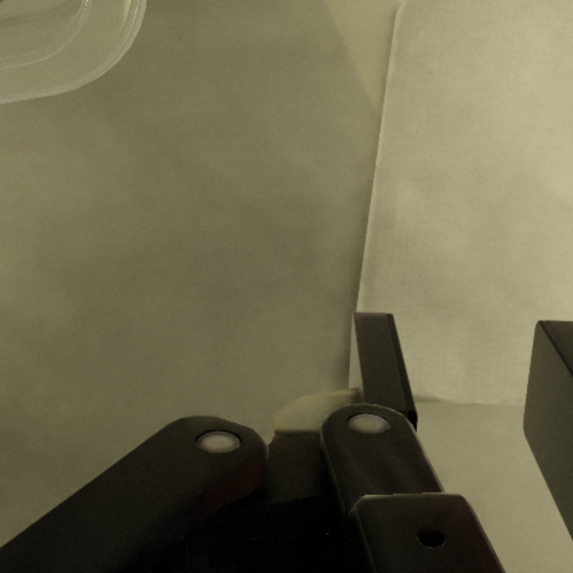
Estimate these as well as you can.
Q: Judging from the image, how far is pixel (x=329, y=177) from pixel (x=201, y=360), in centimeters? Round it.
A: They're about 7 cm apart.
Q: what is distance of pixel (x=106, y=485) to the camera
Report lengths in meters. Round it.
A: I'd estimate 0.11 m.
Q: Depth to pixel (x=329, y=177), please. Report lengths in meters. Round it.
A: Close to 0.29 m.
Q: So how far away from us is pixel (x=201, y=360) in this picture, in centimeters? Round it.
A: Depth: 31 cm.
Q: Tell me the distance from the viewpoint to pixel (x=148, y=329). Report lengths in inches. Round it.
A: Looks like 12 in.
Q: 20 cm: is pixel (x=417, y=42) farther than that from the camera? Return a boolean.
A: True
